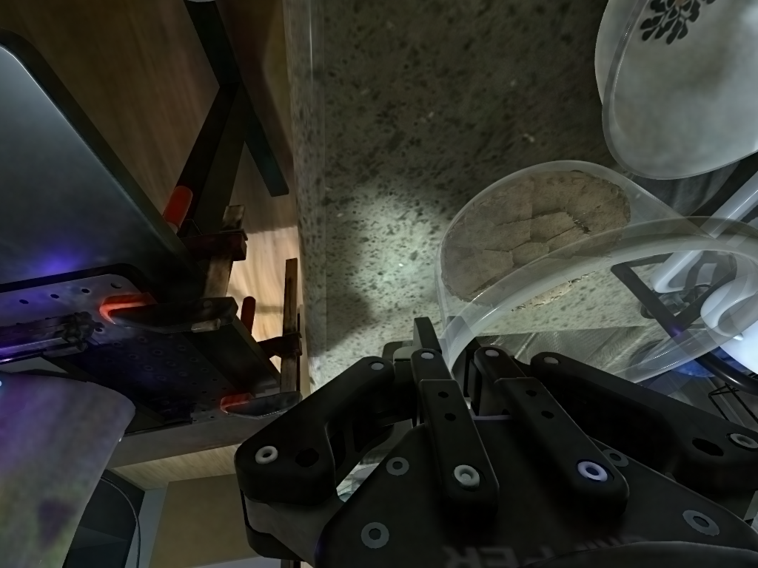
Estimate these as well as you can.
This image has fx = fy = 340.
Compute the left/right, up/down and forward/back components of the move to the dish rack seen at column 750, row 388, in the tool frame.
27.2 centimeters to the right, 8.6 centimeters down and 7.7 centimeters forward.
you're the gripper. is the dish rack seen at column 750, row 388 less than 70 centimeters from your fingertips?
Yep.
